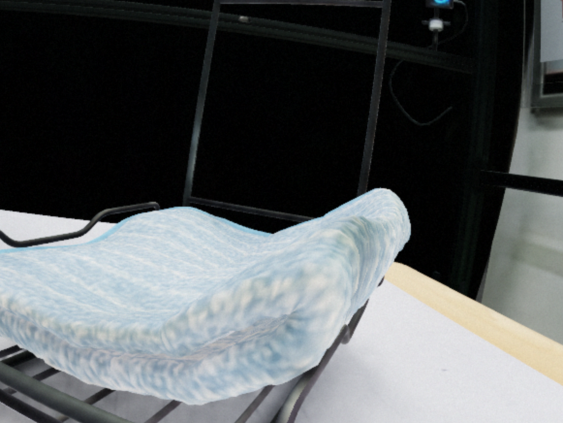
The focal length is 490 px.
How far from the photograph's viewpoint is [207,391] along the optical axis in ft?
0.330

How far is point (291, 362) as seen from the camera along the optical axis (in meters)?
0.093

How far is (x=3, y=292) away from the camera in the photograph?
0.379 ft

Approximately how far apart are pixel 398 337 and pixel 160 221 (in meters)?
0.150

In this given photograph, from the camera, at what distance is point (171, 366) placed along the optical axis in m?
0.107

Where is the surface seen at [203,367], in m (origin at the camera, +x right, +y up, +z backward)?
(-0.016, -0.033, -0.100)

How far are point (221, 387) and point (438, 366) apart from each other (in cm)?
16.8

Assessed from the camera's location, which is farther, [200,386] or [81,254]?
[81,254]

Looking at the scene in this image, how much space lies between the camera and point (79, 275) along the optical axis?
14.7cm

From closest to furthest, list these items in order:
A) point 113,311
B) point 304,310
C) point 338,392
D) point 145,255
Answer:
point 304,310 → point 113,311 → point 145,255 → point 338,392

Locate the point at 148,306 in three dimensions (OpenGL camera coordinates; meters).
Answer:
(-0.038, -0.028, -0.138)

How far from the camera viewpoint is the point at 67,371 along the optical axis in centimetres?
11.8

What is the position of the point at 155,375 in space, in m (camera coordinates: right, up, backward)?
(-0.028, -0.038, -0.106)

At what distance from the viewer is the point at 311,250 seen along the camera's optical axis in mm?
93

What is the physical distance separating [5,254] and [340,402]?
0.461 ft

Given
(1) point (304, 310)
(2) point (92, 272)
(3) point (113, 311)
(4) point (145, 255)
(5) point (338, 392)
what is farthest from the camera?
(5) point (338, 392)

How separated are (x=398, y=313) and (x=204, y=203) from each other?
0.145 m

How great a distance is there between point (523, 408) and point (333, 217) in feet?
0.404

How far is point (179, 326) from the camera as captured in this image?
0.314ft

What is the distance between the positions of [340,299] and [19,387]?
7.0 cm

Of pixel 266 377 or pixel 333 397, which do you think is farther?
pixel 333 397

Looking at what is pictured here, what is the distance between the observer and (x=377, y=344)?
0.259 metres
